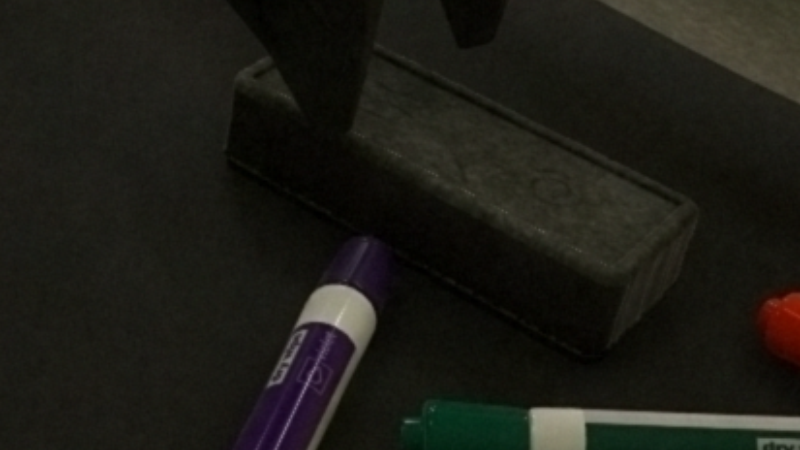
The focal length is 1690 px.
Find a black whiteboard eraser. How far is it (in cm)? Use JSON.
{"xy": [580, 224], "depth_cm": 43.5}
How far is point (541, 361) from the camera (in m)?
0.434
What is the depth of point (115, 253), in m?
0.453
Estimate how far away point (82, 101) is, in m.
0.506
